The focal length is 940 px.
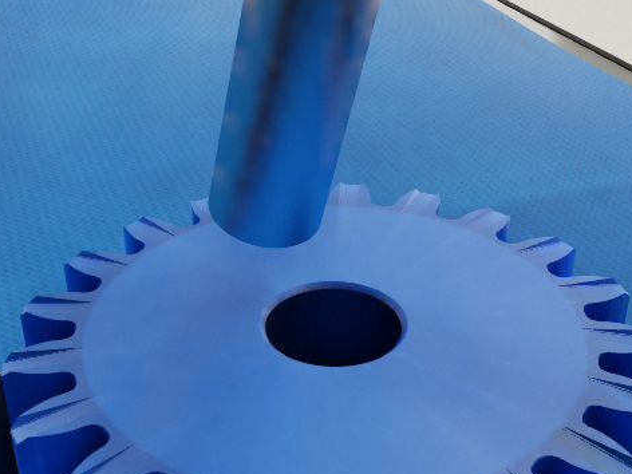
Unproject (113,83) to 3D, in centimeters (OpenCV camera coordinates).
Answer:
(-6.2, -4.7, 28.6)

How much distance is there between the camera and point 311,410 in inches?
3.33

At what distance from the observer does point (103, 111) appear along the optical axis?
0.874 feet

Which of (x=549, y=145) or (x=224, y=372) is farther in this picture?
(x=549, y=145)

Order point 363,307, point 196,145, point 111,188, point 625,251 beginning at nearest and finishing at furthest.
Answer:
point 363,307
point 625,251
point 111,188
point 196,145

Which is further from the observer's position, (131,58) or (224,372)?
(131,58)

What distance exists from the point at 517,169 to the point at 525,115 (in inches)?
1.41

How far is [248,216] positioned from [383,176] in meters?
0.142

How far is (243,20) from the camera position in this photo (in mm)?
83

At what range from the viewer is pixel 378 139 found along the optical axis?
0.250 m

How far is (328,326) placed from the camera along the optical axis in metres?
0.106

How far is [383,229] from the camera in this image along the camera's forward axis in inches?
4.47

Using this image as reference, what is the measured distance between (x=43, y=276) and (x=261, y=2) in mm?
125

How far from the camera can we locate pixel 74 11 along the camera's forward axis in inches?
13.88

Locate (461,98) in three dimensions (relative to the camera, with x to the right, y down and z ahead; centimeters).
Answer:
(4.3, -4.1, 27.6)

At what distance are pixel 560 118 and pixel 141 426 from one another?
20.5 centimetres

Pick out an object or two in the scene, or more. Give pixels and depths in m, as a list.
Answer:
- metal shaft [267, 145]: 0.087 m

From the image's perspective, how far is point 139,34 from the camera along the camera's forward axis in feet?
1.078
